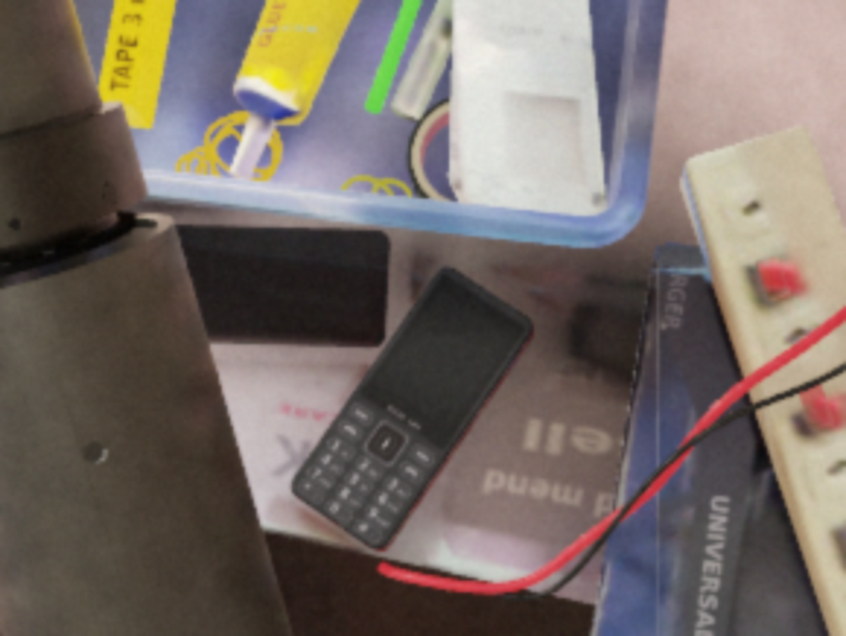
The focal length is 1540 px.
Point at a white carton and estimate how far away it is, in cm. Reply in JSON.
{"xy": [546, 77], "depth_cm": 63.3}
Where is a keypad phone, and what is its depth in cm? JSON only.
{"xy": [371, 444], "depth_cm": 61.7}
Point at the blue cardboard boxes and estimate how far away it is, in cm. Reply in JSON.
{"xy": [634, 582], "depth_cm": 59.1}
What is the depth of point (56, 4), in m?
0.298
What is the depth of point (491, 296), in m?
0.628
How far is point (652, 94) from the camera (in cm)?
59.1
